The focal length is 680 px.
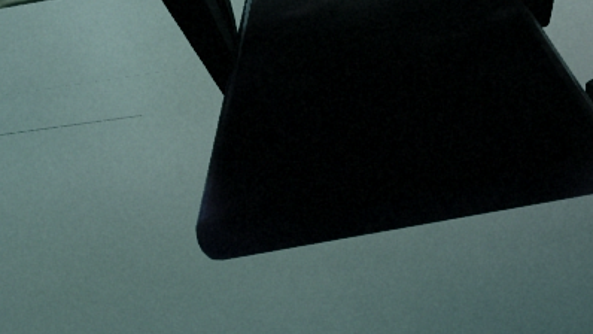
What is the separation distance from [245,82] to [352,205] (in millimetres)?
58

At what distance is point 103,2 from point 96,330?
0.89m

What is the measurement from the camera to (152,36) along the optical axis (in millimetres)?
887

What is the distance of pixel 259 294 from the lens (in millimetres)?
363

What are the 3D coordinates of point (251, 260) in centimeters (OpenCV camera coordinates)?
(-2.6, 5.4, 39.3)

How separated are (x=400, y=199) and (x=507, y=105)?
30 mm

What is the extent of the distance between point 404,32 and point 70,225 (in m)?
0.37

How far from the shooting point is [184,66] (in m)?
0.75

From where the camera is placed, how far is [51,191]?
53.0cm

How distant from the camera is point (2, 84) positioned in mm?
828

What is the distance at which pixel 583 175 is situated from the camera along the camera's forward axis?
11.1 centimetres

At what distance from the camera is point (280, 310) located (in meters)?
0.35

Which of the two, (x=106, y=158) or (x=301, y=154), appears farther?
(x=106, y=158)

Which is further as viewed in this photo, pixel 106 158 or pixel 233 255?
pixel 106 158

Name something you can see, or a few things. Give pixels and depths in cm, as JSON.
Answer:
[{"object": "black phone", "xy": [379, 125], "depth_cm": 13.3}]

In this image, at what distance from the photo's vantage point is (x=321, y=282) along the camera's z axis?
36.2cm

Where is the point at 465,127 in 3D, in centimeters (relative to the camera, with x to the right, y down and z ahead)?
(3.1, -0.7, 12.5)

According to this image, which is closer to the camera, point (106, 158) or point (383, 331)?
point (383, 331)
